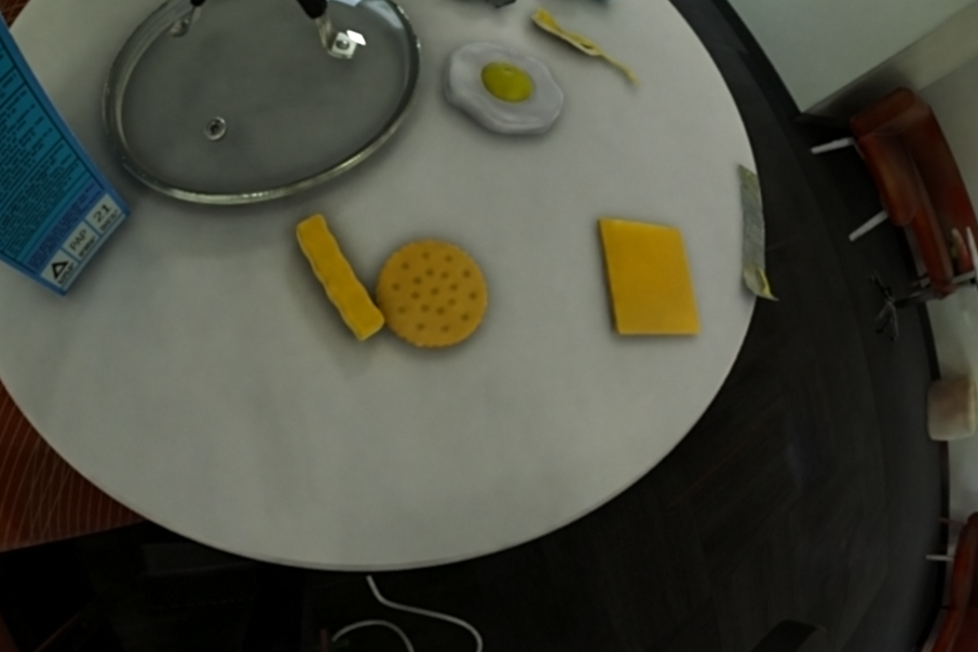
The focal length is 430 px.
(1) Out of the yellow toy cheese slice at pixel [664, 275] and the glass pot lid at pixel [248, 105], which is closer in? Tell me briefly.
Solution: Pretty sure it's the glass pot lid.
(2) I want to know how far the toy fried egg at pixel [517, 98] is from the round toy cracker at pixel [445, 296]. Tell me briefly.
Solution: It's about 4.7 inches.
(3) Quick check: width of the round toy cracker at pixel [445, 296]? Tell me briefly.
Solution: Close to 1.9 inches.
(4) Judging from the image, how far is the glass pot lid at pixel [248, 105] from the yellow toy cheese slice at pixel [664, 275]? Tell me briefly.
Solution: 8.9 inches
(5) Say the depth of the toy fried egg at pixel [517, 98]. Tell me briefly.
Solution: Estimated at 8.6 inches.
